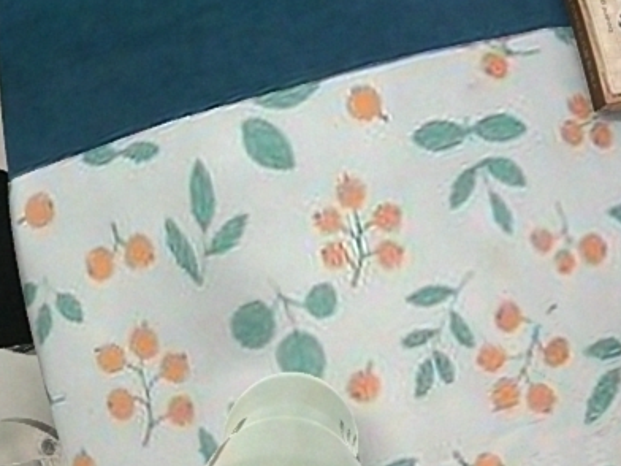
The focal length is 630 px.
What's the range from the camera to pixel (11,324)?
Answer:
43.6 centimetres
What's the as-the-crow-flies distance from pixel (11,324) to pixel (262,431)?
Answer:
32.0 centimetres
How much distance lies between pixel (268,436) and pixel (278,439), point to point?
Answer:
0.6 centimetres
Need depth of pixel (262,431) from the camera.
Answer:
19.3 centimetres
